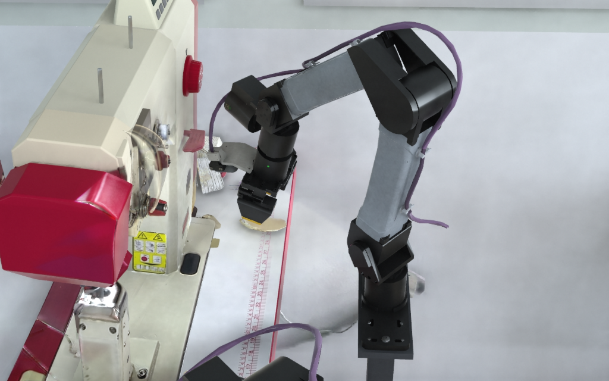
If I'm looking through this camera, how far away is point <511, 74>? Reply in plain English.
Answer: Looks like 150 centimetres.
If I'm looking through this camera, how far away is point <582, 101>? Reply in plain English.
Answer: Looks like 152 centimetres.
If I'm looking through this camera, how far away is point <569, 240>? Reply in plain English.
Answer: Looks like 172 centimetres.
